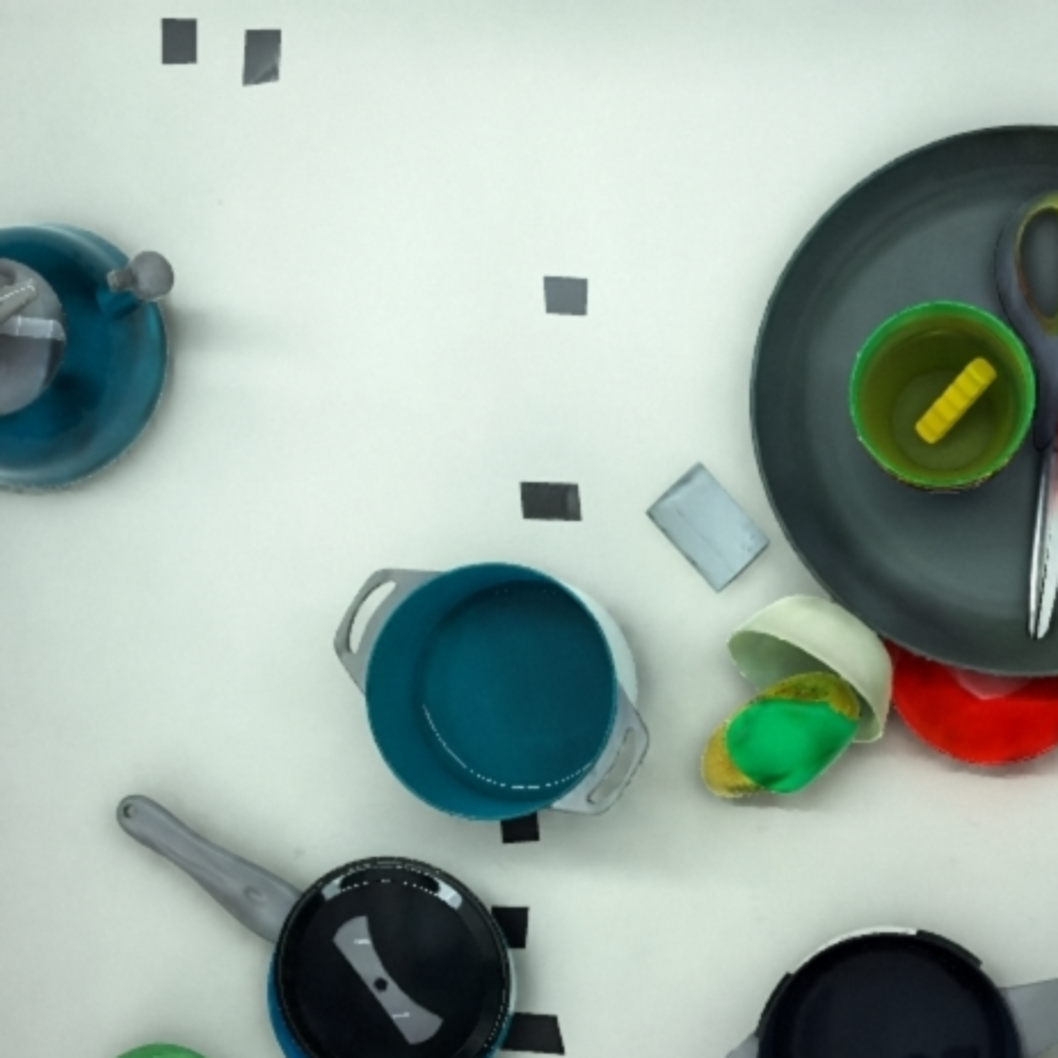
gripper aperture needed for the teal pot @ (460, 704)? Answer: 0.12 m.
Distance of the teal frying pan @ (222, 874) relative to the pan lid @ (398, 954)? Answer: 0.09 m.
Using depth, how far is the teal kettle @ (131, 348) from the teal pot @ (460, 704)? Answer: 0.23 m.
